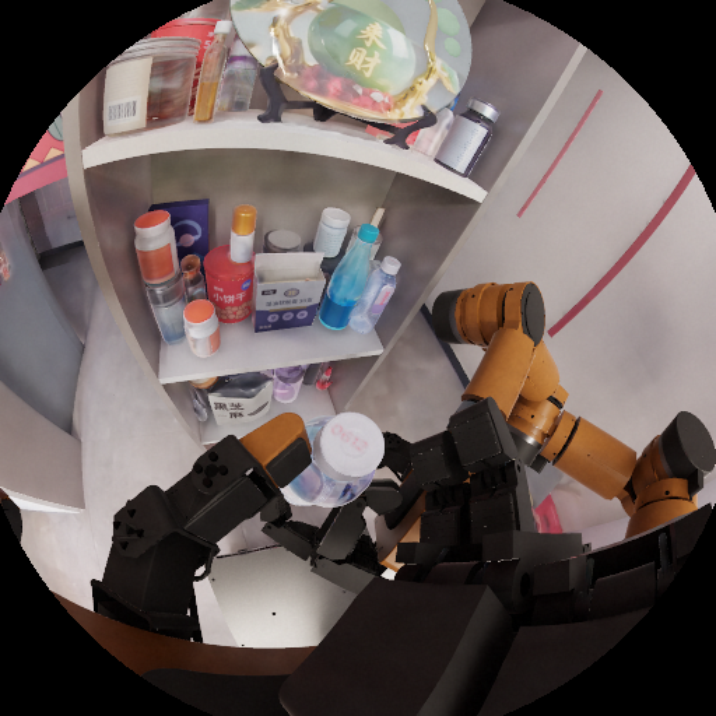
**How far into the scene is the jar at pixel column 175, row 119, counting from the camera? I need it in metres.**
approximately 0.123m

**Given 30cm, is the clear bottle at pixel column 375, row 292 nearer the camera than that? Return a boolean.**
false

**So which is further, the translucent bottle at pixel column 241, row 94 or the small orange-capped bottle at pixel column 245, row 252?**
the small orange-capped bottle

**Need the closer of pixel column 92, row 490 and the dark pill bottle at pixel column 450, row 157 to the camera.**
the dark pill bottle at pixel column 450, row 157

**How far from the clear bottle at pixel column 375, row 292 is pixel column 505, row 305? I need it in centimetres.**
approximately 25.5cm

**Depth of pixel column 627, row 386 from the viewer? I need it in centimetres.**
approximately 79.8cm

